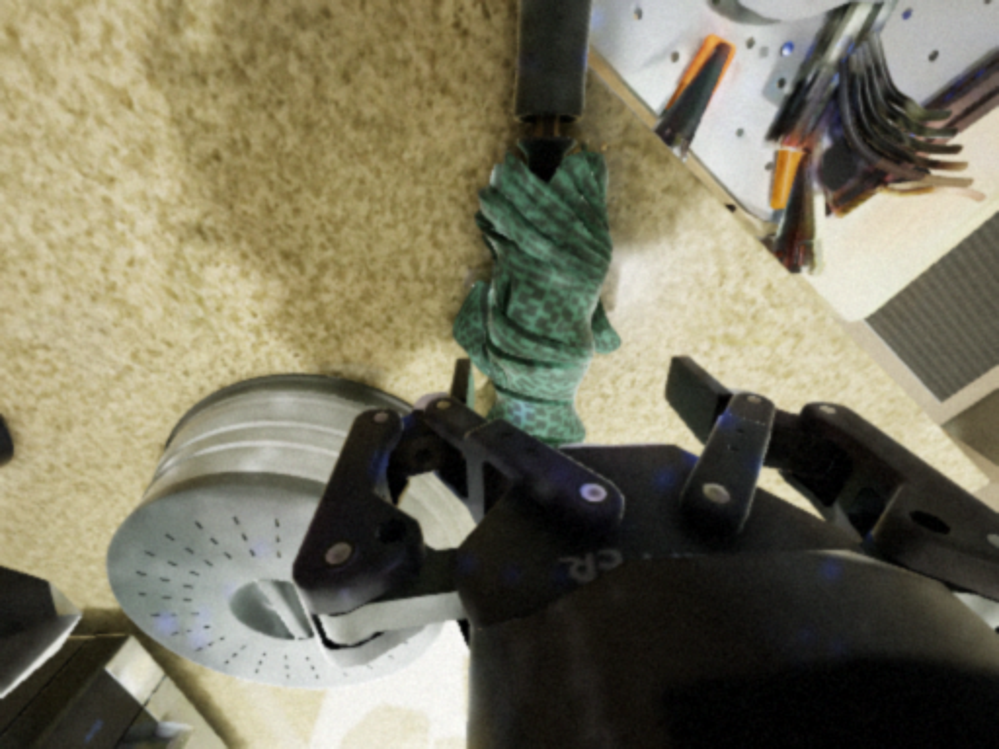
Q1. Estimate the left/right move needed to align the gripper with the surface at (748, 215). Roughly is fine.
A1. right 8 in

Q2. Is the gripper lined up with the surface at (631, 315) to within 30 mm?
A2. nope

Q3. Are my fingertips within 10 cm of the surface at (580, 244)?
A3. yep

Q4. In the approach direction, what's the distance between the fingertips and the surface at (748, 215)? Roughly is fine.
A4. ~8 in

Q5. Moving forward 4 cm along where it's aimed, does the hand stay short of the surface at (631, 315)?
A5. yep

